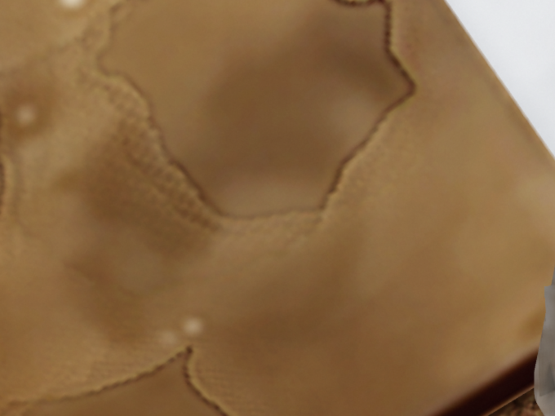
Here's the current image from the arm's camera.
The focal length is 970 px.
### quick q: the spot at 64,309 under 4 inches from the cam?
No

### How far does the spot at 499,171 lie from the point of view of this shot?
6.0 inches

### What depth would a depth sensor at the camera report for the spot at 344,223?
6.1 inches

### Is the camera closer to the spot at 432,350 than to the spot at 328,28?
No

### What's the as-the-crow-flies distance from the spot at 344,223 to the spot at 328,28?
1.2 inches

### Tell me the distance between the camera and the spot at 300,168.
5.9 inches

